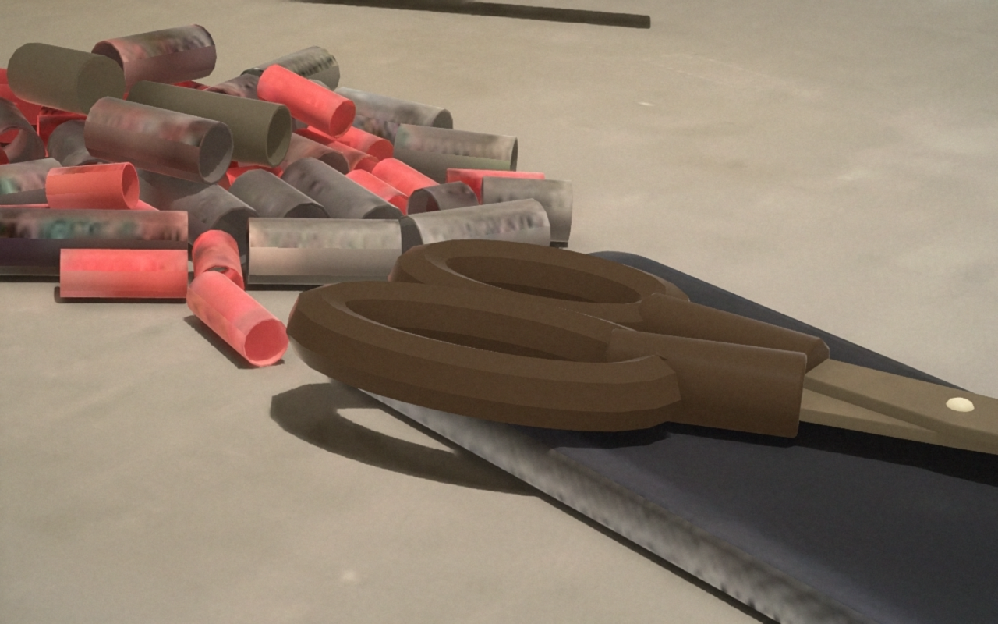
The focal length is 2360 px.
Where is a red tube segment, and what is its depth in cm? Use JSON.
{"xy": [220, 292], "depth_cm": 38.0}
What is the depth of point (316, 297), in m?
0.349
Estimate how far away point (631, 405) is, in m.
0.330
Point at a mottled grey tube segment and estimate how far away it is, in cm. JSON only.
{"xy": [133, 140], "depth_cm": 41.8}
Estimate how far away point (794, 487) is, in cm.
32.4
